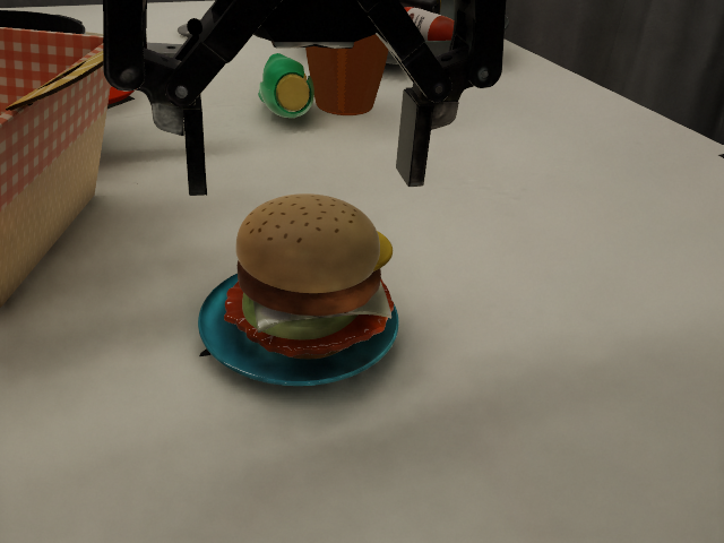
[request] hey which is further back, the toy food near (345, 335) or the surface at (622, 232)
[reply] surface at (622, 232)
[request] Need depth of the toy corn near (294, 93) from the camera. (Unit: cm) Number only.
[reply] 56
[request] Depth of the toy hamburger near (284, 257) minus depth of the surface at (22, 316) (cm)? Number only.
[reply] -6
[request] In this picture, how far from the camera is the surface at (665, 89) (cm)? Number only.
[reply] 199
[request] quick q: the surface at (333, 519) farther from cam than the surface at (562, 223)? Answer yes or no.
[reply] no
